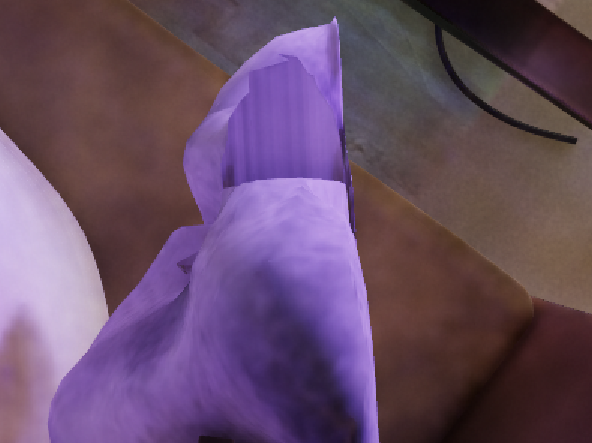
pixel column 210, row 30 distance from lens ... 91.0 cm.
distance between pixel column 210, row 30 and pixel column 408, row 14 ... 26.2 cm.
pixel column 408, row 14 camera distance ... 92.9 cm.
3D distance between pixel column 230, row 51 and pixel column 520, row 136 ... 40.1 cm.
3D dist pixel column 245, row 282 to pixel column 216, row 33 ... 84.3 cm.
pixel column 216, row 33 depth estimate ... 91.0 cm.
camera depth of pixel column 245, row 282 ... 11.4 cm.
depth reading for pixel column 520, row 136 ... 94.2 cm.
